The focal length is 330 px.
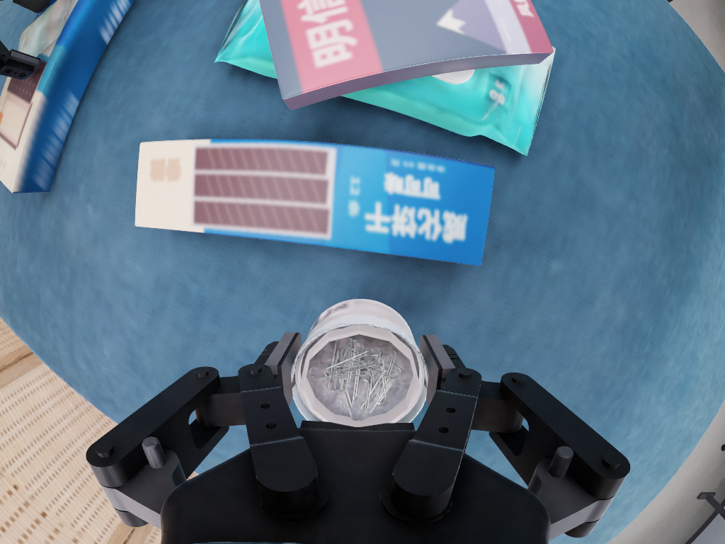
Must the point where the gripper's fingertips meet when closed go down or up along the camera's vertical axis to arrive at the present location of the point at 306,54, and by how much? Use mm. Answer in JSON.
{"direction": "up", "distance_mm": 143}

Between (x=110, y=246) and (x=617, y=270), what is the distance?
427 millimetres

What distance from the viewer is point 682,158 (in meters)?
0.20

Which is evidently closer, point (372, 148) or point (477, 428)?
point (477, 428)

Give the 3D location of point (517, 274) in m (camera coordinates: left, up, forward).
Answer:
(-0.113, -0.002, 0.219)

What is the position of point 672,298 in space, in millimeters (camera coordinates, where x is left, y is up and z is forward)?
(-310, -27, 222)

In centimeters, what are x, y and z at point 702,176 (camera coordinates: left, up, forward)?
(-35.5, 9.9, 19.7)

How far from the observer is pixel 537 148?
0.660 feet

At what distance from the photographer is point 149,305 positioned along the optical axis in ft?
0.74

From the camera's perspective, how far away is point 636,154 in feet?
0.65

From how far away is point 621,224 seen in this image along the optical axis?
8.27 inches

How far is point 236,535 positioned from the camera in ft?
0.14

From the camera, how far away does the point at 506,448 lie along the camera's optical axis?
92 millimetres

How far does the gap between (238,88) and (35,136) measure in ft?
0.64

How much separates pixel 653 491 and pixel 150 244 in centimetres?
73.6

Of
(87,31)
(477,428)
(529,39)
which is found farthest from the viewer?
(87,31)

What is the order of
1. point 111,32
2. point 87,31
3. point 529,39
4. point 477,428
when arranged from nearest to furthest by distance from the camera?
point 477,428, point 529,39, point 87,31, point 111,32

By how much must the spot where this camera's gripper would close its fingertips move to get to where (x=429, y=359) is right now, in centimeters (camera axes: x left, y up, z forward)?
(-2.8, 0.3, -2.1)

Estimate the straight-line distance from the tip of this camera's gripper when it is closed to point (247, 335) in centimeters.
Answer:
11.7

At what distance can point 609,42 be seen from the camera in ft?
0.58

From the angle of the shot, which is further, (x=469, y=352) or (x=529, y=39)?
(x=469, y=352)

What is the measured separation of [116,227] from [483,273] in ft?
0.95

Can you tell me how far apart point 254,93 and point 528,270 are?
0.764 feet

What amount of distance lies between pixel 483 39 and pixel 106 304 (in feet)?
1.11

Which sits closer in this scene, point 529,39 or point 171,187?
point 529,39

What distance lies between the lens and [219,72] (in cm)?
19.2

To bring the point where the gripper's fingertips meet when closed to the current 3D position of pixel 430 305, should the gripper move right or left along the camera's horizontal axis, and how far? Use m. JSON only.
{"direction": "right", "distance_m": 0.049}
